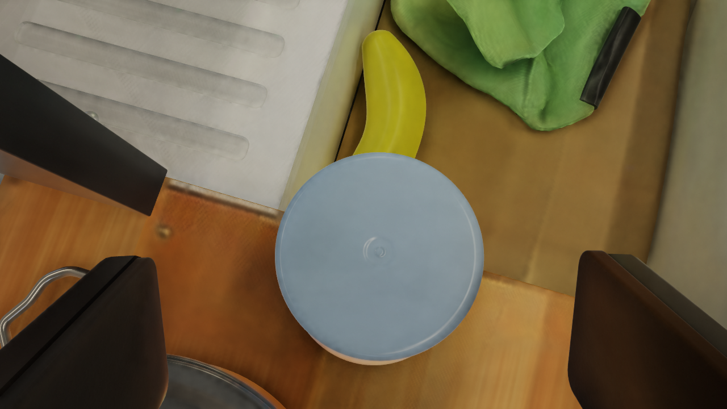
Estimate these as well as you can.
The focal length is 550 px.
(1) Which of the light blue cup near (386, 237) and the yellow banana near (386, 59) is the camera farther from? Reply in plain English.
Solution: Of the light blue cup near (386, 237) and the yellow banana near (386, 59), the camera is farther from the yellow banana.
(2) Of the spot at (602, 15) and the spot at (101, 295), which lies nearer to the camera? Reply in plain English.
Solution: For the spot at (602, 15) versus the spot at (101, 295), closer to the camera is the spot at (101, 295).
(3) I'm wondering how far the yellow banana near (386, 59) is from the light blue cup near (386, 237). Use inches. Reply in plain English.
Solution: Measured in 3D, the distance from the light blue cup near (386, 237) to the yellow banana near (386, 59) is 6.6 inches.
(4) Say the depth of the spot at (349, 125). Use inches. Reply in plain English.
Solution: Relative to the camera, the spot at (349, 125) sits at a depth of 11.1 inches.
(5) How do the spot at (203, 113) and the spot at (591, 245) compare, which is closer to the camera? Reply in plain English.
Solution: Of the spot at (203, 113) and the spot at (591, 245), the one in front from the camera's view is the spot at (203, 113).
(6) From the camera's point of view, is the spot at (491, 353) more than 15 inches away? (yes/no)
Solution: no
(7) Quick check: how far is the spot at (203, 113) from the spot at (349, 125)? Use inches. Reply in plain English.
Solution: The Euclidean distance from the spot at (203, 113) to the spot at (349, 125) measures 4.6 inches.
